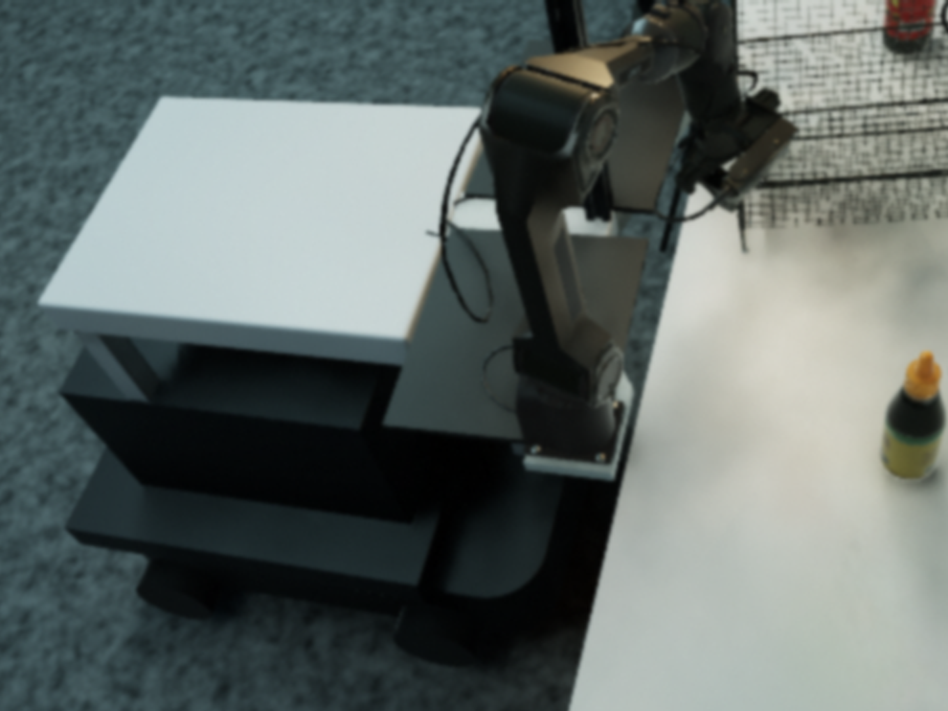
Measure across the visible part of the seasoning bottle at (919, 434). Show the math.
True span ≈ 5.5 cm
Endpoints: (883, 428), (943, 438)
Span in the image = √((943 - 883)² + (438 - 428)²) = 61 px
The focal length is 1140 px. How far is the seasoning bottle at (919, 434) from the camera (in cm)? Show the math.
Depth = focal length · true span / span in the image = 1140 · 5.5 / 61 = 102.8 cm
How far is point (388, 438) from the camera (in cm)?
166.1
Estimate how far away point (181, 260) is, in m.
1.483
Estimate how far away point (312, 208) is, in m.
1.496
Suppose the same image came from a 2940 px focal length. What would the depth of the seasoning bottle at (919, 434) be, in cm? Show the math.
Depth = focal length · true span / span in the image = 2940 · 5.5 / 61 = 265.1 cm
